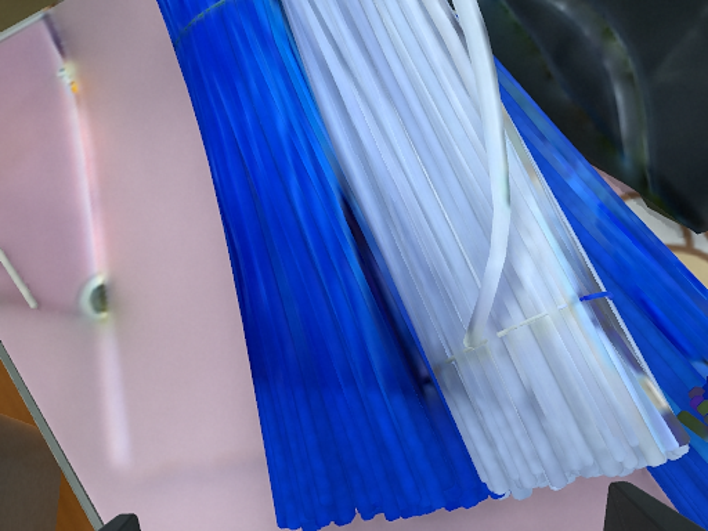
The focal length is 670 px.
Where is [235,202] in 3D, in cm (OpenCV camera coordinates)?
(-4.8, -2.5, 26.9)

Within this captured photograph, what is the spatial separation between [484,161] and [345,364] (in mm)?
85

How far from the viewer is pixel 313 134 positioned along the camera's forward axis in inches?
10.67

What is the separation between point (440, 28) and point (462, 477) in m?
0.16

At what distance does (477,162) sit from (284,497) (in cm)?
13.1

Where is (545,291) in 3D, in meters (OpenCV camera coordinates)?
(0.061, 0.008, 0.213)

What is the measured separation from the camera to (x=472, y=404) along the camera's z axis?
0.22 m

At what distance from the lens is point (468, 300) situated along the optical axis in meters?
0.22

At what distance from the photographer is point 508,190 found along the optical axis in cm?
20.4

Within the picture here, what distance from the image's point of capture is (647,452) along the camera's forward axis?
195 millimetres

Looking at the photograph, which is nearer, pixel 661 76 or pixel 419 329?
pixel 419 329

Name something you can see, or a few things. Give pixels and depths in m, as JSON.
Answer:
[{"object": "thin pale stick", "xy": [4, 259], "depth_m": 0.306}]

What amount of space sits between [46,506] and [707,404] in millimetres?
481

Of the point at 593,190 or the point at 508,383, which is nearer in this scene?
the point at 508,383

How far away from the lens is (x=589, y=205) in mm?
254

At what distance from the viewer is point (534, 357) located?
209 millimetres

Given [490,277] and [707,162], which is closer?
[490,277]

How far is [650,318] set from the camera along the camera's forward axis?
23.9 centimetres
